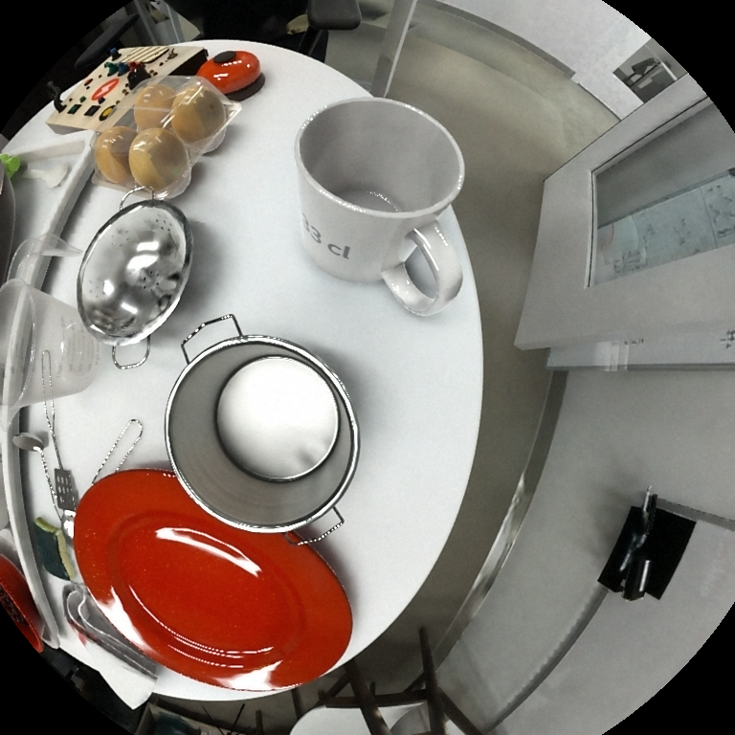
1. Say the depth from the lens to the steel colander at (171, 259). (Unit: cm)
17.5
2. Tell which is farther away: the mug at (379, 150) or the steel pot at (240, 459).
steel pot
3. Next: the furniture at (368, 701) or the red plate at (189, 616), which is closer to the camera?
red plate
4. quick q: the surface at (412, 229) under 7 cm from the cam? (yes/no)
No.
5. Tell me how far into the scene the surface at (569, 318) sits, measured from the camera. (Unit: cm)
75.4
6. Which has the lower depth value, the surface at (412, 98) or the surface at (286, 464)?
surface at (286, 464)
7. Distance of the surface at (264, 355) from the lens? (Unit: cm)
19.1
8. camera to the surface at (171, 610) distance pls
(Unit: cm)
16.9
